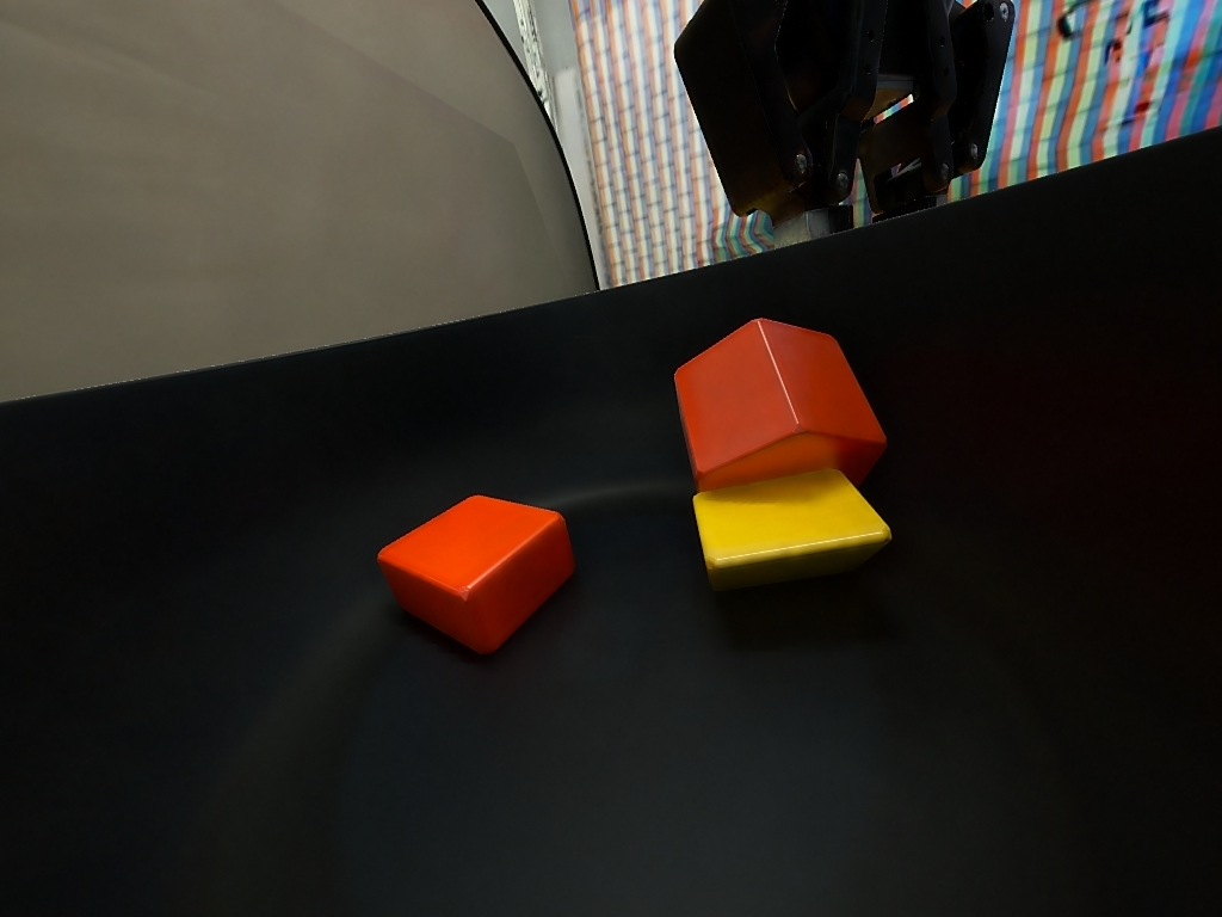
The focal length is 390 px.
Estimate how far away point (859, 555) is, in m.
0.06
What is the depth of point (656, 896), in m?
0.04
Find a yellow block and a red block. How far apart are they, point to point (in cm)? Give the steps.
Yellow block: pixel (833, 521), depth: about 6.2 cm
Red block: pixel (488, 551), depth: about 7.9 cm
Offset in the image plane: about 6.1 cm
Depth offset = 7.9 - 6.2 = 1.7 cm
Straight-line distance = sqrt(offset in the image plane^2 + depth offset^2) = sqrt(6.1^2 + 1.7^2) = 6.3 cm
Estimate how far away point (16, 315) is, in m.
0.32
